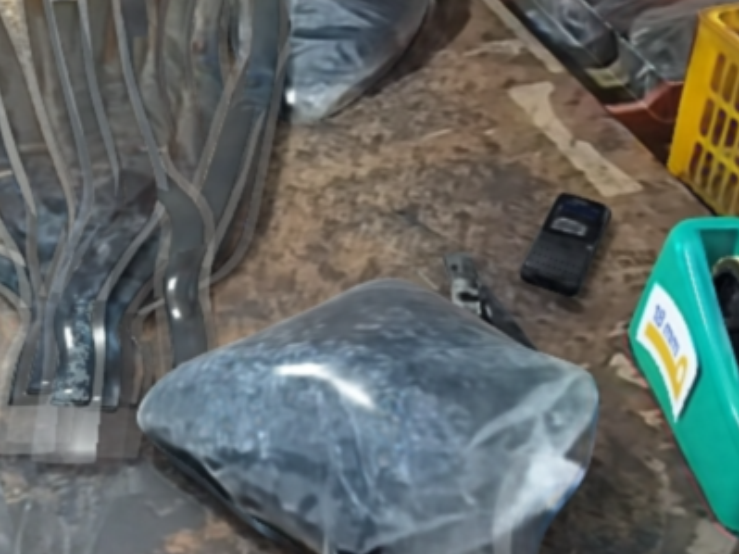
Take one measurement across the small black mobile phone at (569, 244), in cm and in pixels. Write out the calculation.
Actual span ≈ 4.8 cm
Edge pixels: (539, 231), (594, 256)
Span in the image = sqrt((594 - 539)^2 + (256 - 231)^2) = 60 px
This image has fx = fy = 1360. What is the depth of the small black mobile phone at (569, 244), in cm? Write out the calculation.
Distance = focal length * actual span / span in the image = 1360 * 4.8 / 60 = 108.8 cm
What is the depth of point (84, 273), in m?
0.98
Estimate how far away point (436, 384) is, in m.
0.81
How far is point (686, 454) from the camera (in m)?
0.90
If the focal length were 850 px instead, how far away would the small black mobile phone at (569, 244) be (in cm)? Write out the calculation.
Distance = focal length * actual span / span in the image = 850 * 4.8 / 60 = 68.0 cm
